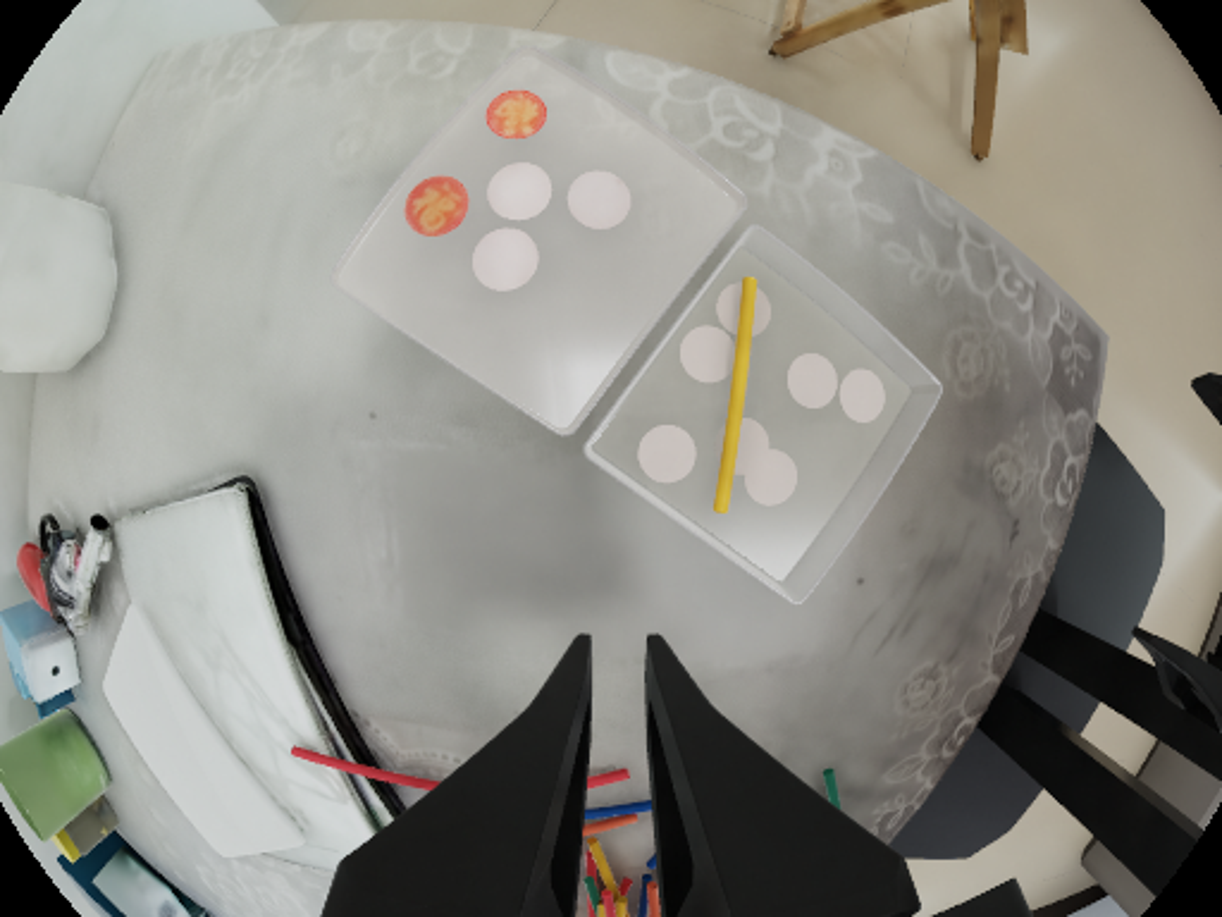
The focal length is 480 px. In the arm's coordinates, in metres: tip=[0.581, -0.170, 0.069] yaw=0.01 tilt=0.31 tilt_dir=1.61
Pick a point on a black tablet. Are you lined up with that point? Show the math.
Black tablet: at (337, 710)
Where the gripper would land: (619, 580)
Error right in the picture ≈ -0.116 m
Error up in the picture ≈ -0.063 m
Picture right, in the arm's axes = (cos(yaw), sin(yaw)) = (cos(0.01), sin(0.01)) = (1.000, 0.010)
Picture up, in the arm's axes = (-sin(yaw), cos(yaw)) = (-0.010, 1.000)
Move = error right * picture right + error up * picture up = -0.116 * (1.000, 0.010) + (-0.063) * (-0.010, 1.000) = (-0.115, -0.064) m
Goal = tip + move = (0.581, -0.170) + (-0.115, -0.064) = (0.466, -0.234) m
Length of the move = sqrt((-0.115)^2 + (-0.064)^2) = 0.132 m
Lined up (within 0.02 m)? 0.132 >= 0.02, so no
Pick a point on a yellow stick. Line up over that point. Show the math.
Yellow stick: at (724, 493)
Where the gripper would land: (619, 580)
Error right in the picture ≈ 0.032 m
Error up in the picture ≈ 0.031 m
Picture right, in the arm's axes = (cos(yaw), sin(yaw)) = (cos(0.01), sin(0.01)) = (1.000, 0.010)
Picture up, in the arm's axes = (-sin(yaw), cos(yaw)) = (-0.010, 1.000)
Move = error right * picture right + error up * picture up = 0.032 * (1.000, 0.010) + 0.031 * (-0.010, 1.000) = (0.032, 0.031) m
Goal = tip + move = (0.581, -0.170) + (0.032, 0.031) = (0.613, -0.139) m
Length of the move = sqrt(0.032^2 + 0.031^2) = 0.045 m
Lined up before moving (within 0.02 m)? 0.045 >= 0.02, so no
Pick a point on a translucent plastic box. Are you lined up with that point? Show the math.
Translucent plastic box: at (471, 244)
Where the gripper would land: (619, 580)
Error right in the picture ≈ -0.042 m
Error up in the picture ≈ 0.104 m
Picture right, in the arm's axes = (cos(yaw), sin(yaw)) = (cos(0.01), sin(0.01)) = (1.000, 0.010)
Picture up, in the arm's axes = (-sin(yaw), cos(yaw)) = (-0.010, 1.000)
Move = error right * picture right + error up * picture up = -0.042 * (1.000, 0.010) + 0.104 * (-0.010, 1.000) = (-0.043, 0.104) m
Goal = tip + move = (0.581, -0.170) + (-0.043, 0.104) = (0.538, -0.066) m
Length of the move = sqrt((-0.043)^2 + 0.104^2) = 0.113 m
Lined up (within 0.02 m)? 0.113 >= 0.02, so no
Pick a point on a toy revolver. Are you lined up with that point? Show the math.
Toy revolver: at (77, 571)
Where the gripper would land: (619, 580)
Error right in the picture ≈ -0.297 m
Error up in the picture ≈ -0.020 m
Picture right, in the arm's axes = (cos(yaw), sin(yaw)) = (cos(0.01), sin(0.01)) = (1.000, 0.010)
Picture up, in the arm's axes = (-sin(yaw), cos(yaw)) = (-0.010, 1.000)
Move = error right * picture right + error up * picture up = -0.297 * (1.000, 0.010) + (-0.020) * (-0.010, 1.000) = (-0.297, -0.023) m
Goal = tip + move = (0.581, -0.170) + (-0.297, -0.023) = (0.284, -0.193) m
Length of the move = sqrt((-0.297)^2 + (-0.023)^2) = 0.298 m
Lined up (within 0.02 m)? 0.298 >= 0.02, so no
